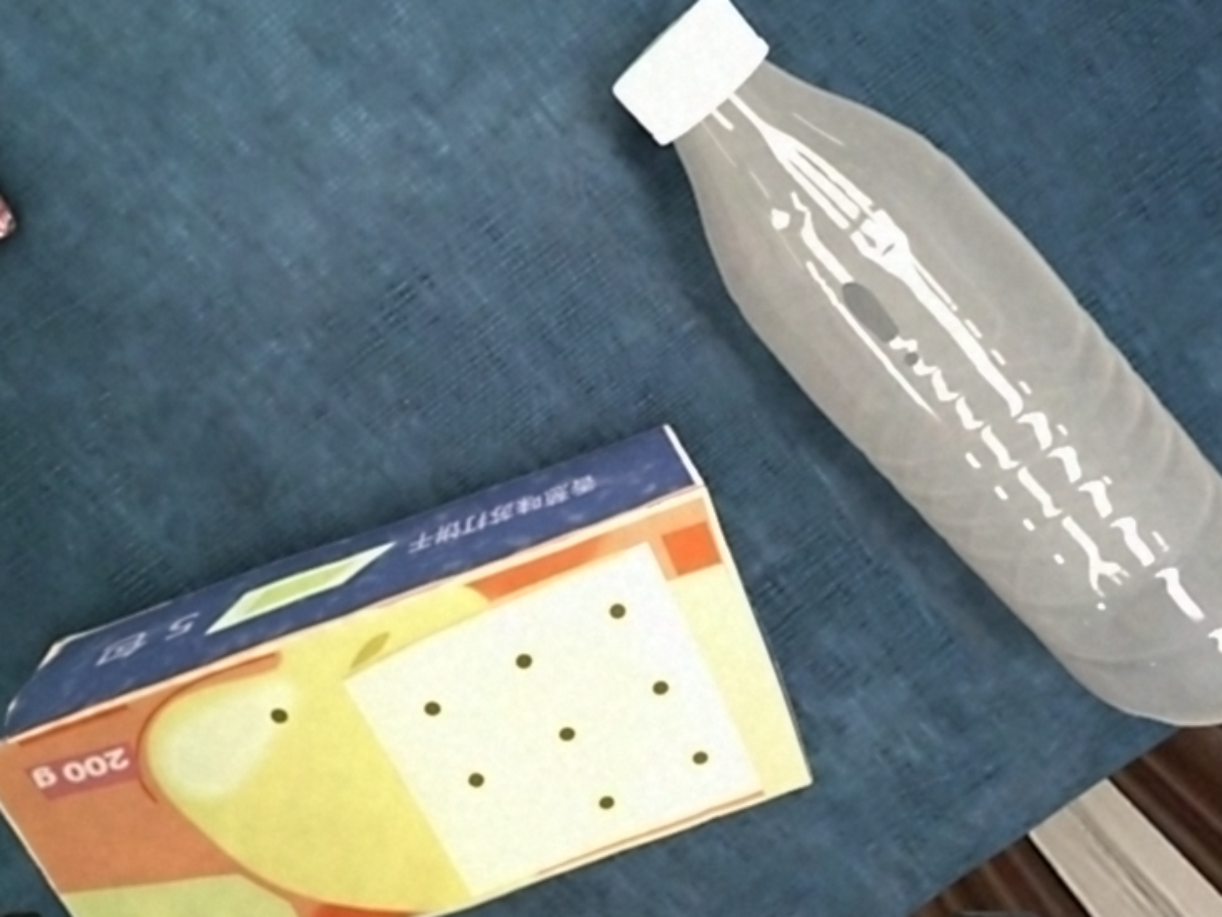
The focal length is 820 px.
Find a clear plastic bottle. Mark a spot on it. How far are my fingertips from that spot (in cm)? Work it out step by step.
Where the fingertips would meet: pixel (497, 915), depth ≈ 8.5 cm
Clear plastic bottle: pixel (1021, 457), depth ≈ 18.9 cm
Forward = object depth - fingertip depth = 18.9 - 8.5 = 10.4 cm
Right of the fingertips ≈ 11.6 cm
Down from the fingertips ≈ -3.3 cm
Total distance = √(forward² + right² + down²) = √(10.4² + 11.6² + (-3.3)²) = 15.9 cm
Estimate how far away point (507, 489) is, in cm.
24.5
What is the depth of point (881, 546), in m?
0.263
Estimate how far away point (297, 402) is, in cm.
24.2
